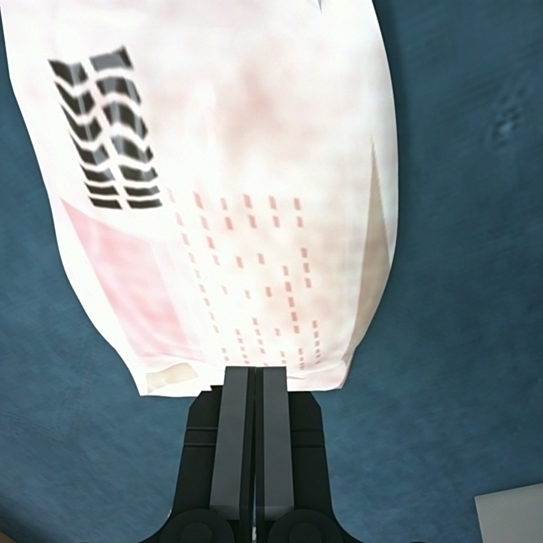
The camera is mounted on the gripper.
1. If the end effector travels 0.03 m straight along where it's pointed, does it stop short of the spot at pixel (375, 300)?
yes
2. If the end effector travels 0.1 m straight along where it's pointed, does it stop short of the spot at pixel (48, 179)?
no
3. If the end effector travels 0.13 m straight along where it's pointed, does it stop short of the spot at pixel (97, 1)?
no
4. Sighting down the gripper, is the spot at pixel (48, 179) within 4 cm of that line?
no
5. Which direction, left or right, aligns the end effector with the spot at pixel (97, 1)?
left
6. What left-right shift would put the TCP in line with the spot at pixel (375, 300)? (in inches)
right: 1.5 in
